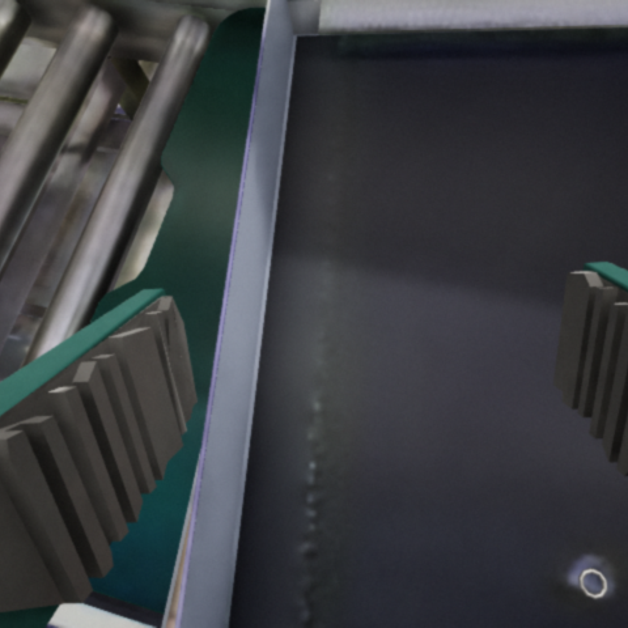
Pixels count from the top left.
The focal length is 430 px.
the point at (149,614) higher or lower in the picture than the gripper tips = lower
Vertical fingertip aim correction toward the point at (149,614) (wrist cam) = down
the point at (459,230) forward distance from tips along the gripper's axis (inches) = 5
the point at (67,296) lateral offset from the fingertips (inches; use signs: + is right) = -9
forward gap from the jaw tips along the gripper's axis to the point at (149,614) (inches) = 4
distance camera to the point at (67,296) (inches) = 14
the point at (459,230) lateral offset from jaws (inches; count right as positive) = +2
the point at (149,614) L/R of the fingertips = left
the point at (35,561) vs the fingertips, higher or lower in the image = lower
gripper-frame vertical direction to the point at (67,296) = down
